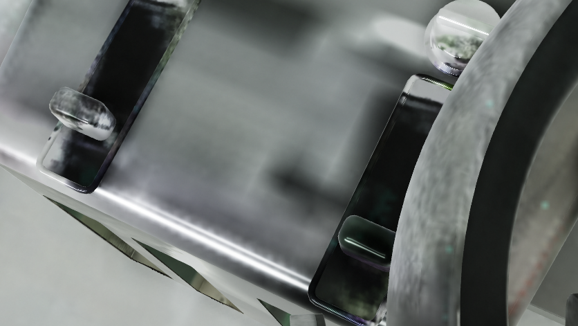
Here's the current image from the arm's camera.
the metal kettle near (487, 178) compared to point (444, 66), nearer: the metal kettle near (487, 178)
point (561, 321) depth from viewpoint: 19.9in
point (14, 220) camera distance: 23.1in
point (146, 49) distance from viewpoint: 13.5in
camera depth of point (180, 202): 12.6in
